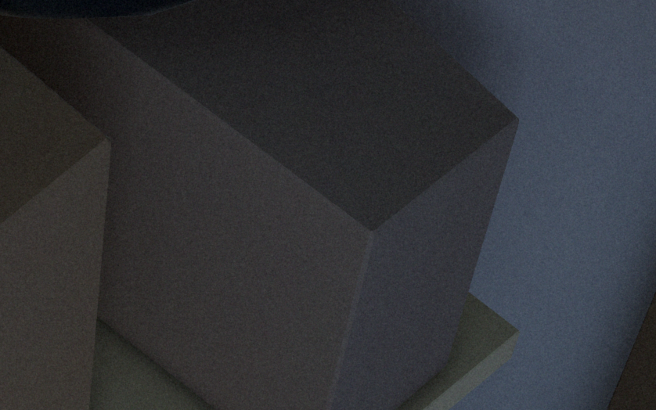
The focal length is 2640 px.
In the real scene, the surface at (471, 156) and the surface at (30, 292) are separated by 0.23 m, point to point.
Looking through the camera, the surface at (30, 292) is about 1.26 m away.
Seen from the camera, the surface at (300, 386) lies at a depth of 1.37 m.
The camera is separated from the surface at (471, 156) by 1.31 m.
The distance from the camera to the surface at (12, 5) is 1.30 m.
